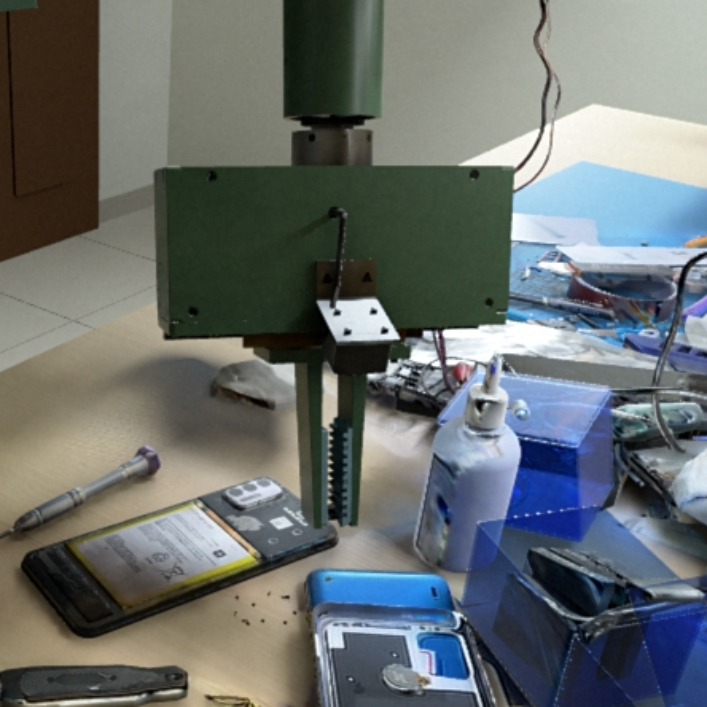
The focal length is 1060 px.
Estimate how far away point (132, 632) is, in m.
0.522
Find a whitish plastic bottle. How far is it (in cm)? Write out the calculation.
Location: (473, 489)
Endpoints: (446, 571), (500, 352)
Apparent size = √((500 − 446)² + (571 − 352)²) = 226 px
Real size ≈ 12.4 cm
Depth = focal length × real size ÷ apparent size = 1060 × 12.4 ÷ 226 = 58.2 cm
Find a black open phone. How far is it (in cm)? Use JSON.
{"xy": [105, 570], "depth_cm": 54.9}
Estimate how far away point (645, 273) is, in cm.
92.6
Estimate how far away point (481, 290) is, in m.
0.473
